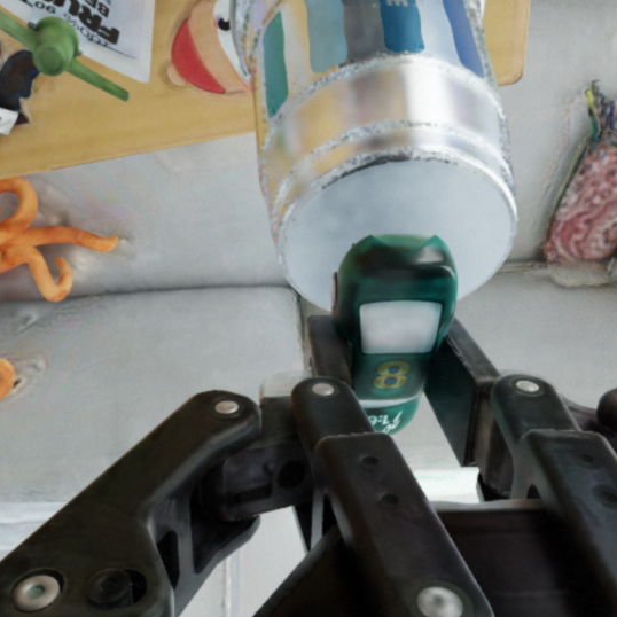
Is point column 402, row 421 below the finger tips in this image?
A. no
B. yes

B.

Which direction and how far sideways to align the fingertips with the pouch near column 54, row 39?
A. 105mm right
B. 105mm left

B.

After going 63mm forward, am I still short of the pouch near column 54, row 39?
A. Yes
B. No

A.

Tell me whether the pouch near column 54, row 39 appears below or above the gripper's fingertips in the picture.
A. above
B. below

A.

